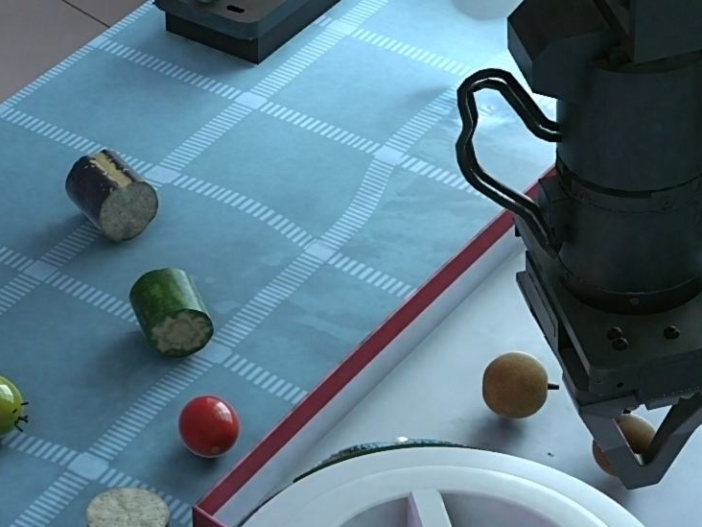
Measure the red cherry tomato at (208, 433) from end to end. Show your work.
Actual span ≈ 2.6 cm
Endpoints: (208, 395), (208, 456)
Apparent span = 456 - 395 = 61 px
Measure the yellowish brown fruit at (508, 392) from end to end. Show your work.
Actual span ≈ 2.9 cm
Endpoints: (491, 410), (539, 361)
Apparent span = √((539 - 491)² + (410 - 361)²) = 69 px
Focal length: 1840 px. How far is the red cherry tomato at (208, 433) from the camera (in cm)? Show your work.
Depth = focal length · actual span / apparent span = 1840 · 2.6 / 61 = 78.4 cm
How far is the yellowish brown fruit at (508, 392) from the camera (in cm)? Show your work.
Depth = focal length · actual span / apparent span = 1840 · 2.9 / 69 = 77.3 cm
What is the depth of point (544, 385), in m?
0.774
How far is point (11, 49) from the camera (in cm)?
214.4
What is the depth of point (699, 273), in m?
0.665
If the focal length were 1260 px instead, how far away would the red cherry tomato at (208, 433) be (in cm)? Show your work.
Depth = focal length · actual span / apparent span = 1260 · 2.6 / 61 = 53.7 cm
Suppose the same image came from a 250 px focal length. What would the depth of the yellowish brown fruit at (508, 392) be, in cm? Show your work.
Depth = focal length · actual span / apparent span = 250 · 2.9 / 69 = 10.5 cm
